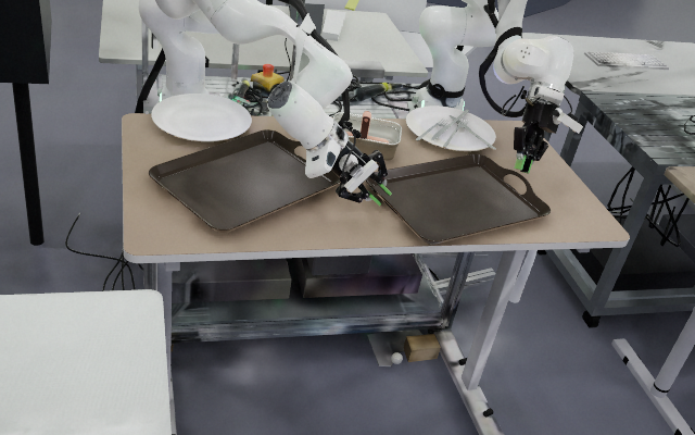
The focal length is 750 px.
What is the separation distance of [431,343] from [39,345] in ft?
5.294

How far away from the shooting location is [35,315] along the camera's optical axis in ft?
4.343

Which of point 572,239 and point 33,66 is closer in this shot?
point 572,239

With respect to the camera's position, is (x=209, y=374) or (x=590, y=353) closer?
(x=209, y=374)

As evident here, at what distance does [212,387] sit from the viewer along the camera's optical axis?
2.404 meters

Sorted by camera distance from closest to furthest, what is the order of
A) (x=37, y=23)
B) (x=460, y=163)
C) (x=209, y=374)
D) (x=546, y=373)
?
(x=460, y=163)
(x=37, y=23)
(x=209, y=374)
(x=546, y=373)

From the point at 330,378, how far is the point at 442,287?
57.8cm

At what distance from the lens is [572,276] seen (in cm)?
300.0

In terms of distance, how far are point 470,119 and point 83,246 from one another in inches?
62.50

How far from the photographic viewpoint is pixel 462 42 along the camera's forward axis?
226.1cm

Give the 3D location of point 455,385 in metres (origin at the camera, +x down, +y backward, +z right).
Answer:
(0.578, -2.574, 0.372)

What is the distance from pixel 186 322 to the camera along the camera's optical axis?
2.437 metres

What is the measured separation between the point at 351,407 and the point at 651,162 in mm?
1294

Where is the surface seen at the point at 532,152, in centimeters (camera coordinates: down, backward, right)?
(-16.8, -194.7, 48.2)

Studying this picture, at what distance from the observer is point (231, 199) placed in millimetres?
1703

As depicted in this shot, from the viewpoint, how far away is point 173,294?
2.473 metres

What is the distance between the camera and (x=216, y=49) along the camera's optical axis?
2.733 m

